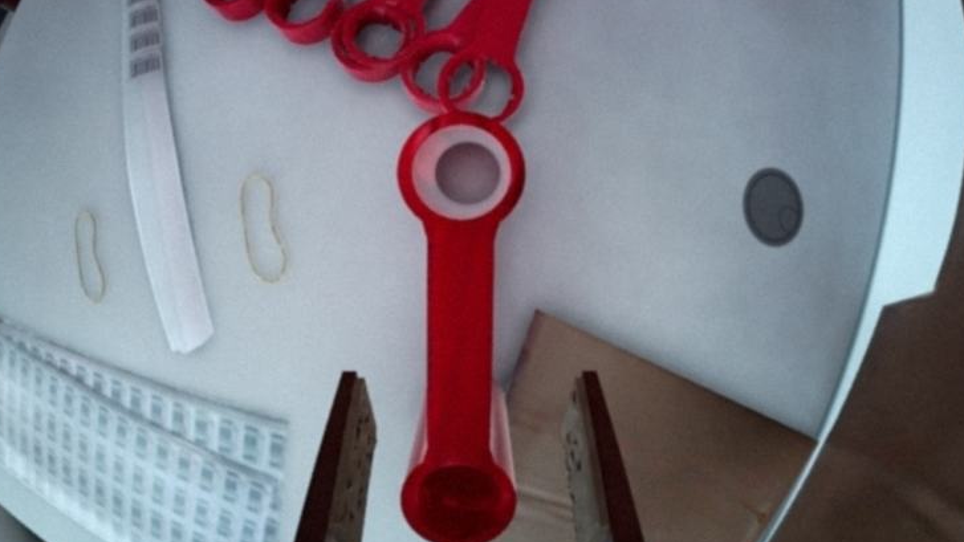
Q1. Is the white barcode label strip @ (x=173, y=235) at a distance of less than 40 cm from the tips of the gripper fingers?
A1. yep

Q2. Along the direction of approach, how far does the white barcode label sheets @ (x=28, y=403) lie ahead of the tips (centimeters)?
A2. about 5.6 cm

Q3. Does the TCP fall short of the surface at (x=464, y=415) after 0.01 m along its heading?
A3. yep

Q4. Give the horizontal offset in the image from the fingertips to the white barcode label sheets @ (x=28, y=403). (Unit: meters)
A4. left 0.307 m

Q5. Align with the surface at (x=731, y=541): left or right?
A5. right

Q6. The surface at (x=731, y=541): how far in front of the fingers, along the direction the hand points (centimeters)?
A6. about 1.5 cm

